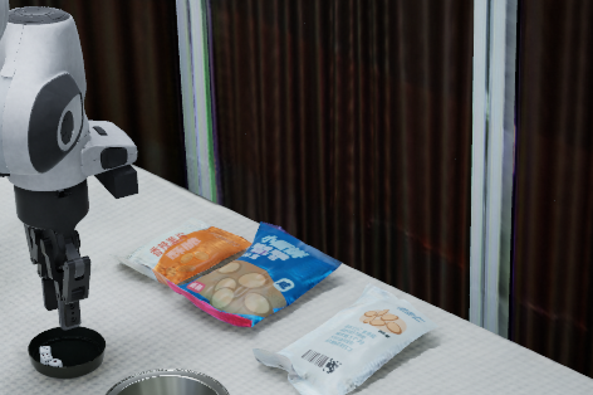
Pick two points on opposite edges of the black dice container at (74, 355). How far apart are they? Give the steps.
Real size ≈ 8.4 cm
Edge pixels: (29, 355), (105, 351)
Size in the image = √((105 - 29)² + (355 - 351)²) = 76 px
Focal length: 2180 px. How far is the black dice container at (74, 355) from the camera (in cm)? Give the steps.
Depth = focal length · real size / size in the image = 2180 · 8.4 / 76 = 240.9 cm
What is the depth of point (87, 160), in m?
2.17
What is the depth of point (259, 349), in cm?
226.6
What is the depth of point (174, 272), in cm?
244.0
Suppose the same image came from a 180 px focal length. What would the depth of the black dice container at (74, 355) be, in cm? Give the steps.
Depth = focal length · real size / size in the image = 180 · 8.4 / 76 = 19.9 cm
